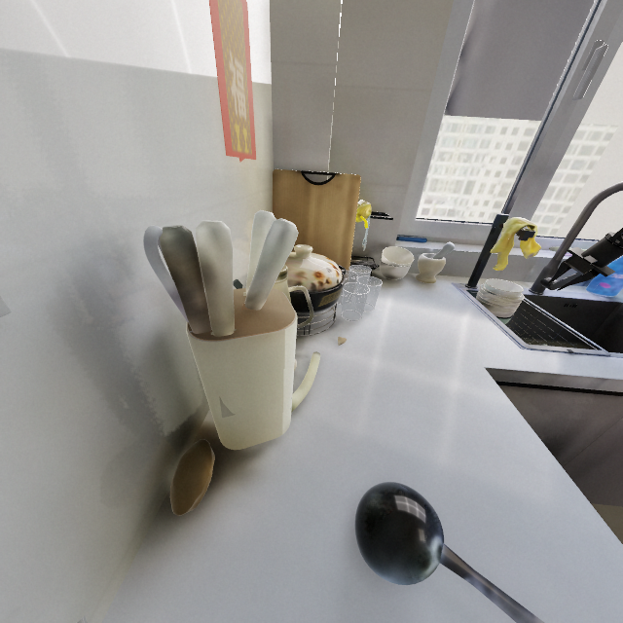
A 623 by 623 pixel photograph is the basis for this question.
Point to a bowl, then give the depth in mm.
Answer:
(509, 287), 878 mm

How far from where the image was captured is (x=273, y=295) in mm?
339

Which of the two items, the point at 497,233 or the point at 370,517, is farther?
the point at 497,233

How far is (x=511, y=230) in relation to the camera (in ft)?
2.503

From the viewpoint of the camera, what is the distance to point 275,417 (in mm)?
354

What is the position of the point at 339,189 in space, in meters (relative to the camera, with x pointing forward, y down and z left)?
(0.747, -0.389, -0.088)

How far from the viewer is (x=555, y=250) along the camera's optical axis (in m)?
1.087

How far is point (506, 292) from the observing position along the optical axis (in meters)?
0.807

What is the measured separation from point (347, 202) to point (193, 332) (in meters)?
0.673

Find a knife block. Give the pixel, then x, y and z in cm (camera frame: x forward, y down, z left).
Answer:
(265, 387), at (31.0, 10.1, 6.1)

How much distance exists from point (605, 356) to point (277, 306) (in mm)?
902

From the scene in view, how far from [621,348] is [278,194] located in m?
1.433

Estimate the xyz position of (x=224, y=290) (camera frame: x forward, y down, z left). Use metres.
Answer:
(0.232, -0.021, 0.086)

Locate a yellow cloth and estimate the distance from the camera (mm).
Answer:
[508, 239], 772 mm

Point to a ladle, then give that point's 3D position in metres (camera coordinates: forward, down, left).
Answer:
(394,549), at (0.240, 0.244, -0.085)

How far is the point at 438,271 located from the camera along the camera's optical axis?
95.4cm

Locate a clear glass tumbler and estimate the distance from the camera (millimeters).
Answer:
(351,296), 660 millimeters

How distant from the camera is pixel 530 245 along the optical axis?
78.7 centimetres

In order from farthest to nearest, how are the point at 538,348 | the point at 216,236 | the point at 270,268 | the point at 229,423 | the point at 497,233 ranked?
the point at 497,233 > the point at 538,348 > the point at 229,423 > the point at 270,268 > the point at 216,236

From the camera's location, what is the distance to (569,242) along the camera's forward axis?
853 mm

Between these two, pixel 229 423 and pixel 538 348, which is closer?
pixel 229 423

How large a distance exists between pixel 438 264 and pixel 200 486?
39.15 inches
